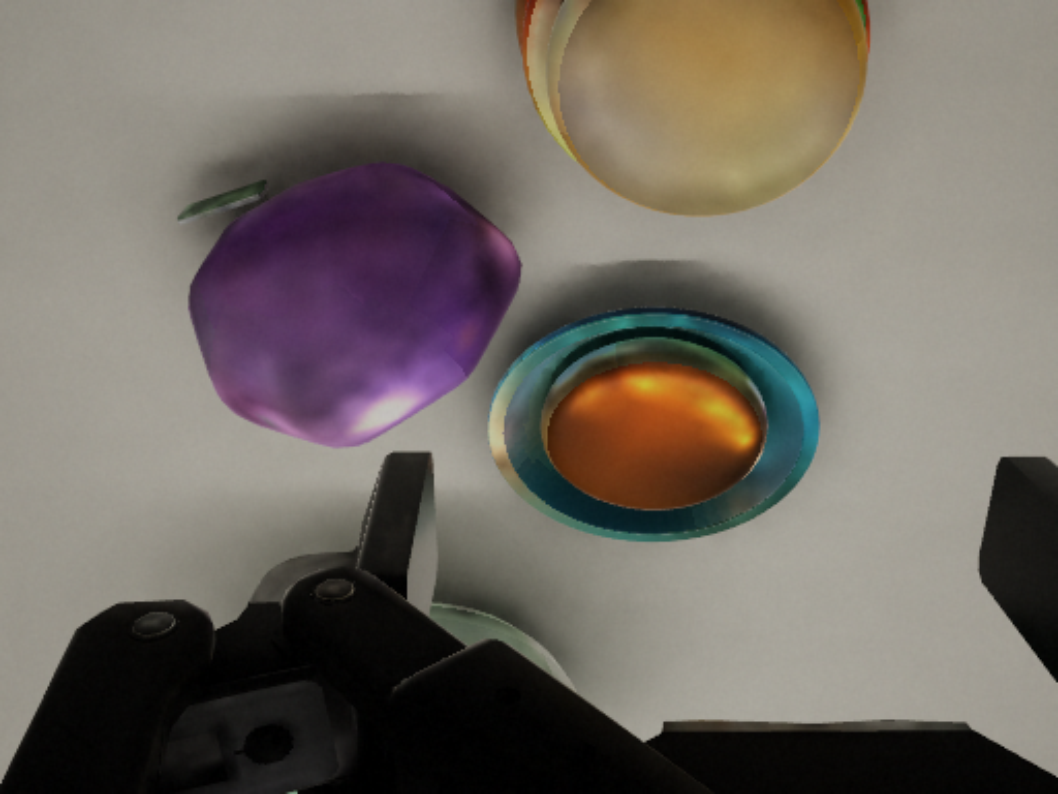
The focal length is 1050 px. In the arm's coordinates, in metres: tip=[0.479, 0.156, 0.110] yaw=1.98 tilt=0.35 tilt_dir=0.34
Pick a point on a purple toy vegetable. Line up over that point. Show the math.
Purple toy vegetable: at (360, 340)
Going straight down, the gripper lands at: (666, 212)
Error right in the image: about -0.069 m
Error up in the image: about -0.025 m
Image right, in the arm's axes = (cos(yaw), sin(yaw)) = (cos(1.98), sin(1.98)) = (-0.398, 0.917)
Image up, in the arm's axes = (-sin(yaw), cos(yaw)) = (-0.917, -0.398)
Move = error right * image right + error up * image up = -0.069 * (-0.398, 0.917) + (-0.025) * (-0.917, -0.398) = (0.050, -0.053) m
Goal = tip + move = (0.479, 0.156) + (0.050, -0.053) = (0.529, 0.103) m
Length of the move = sqrt(0.050^2 + (-0.053)^2) = 0.073 m
Already lined up (within 0.02 m)? 0.073 >= 0.02, so no
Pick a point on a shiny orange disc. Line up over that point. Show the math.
Shiny orange disc: at (701, 433)
Going straight down, the gripper lands at: (666, 212)
Error right in the image: about 0.020 m
Error up in the image: about -0.090 m
Image right, in the arm's axes = (cos(yaw), sin(yaw)) = (cos(1.98), sin(1.98)) = (-0.398, 0.917)
Image up, in the arm's axes = (-sin(yaw), cos(yaw)) = (-0.917, -0.398)
Move = error right * image right + error up * image up = 0.020 * (-0.398, 0.917) + (-0.090) * (-0.917, -0.398) = (0.075, 0.054) m
Goal = tip + move = (0.479, 0.156) + (0.075, 0.054) = (0.554, 0.210) m
Length of the move = sqrt(0.075^2 + 0.054^2) = 0.092 m
Already lined up (within 0.02 m)? 0.092 >= 0.02, so no
